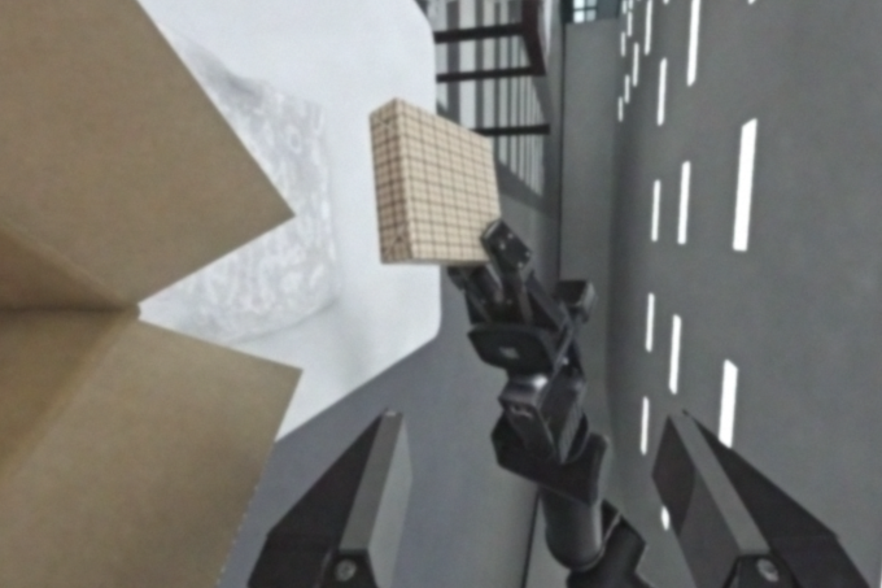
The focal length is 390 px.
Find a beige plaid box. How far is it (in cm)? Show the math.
Position in the image: (450, 218)
Edges: (429, 111), (442, 266)
Size in pixels = √((442 - 429)² + (266 - 111)²) = 156 px
True size ≈ 10.7 cm
Distance from the camera = focal length × true size / size in pixels = 390 × 10.7 / 156 = 26.8 cm
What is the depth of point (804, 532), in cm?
8.4
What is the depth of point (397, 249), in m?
0.25
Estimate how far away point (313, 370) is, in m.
0.42
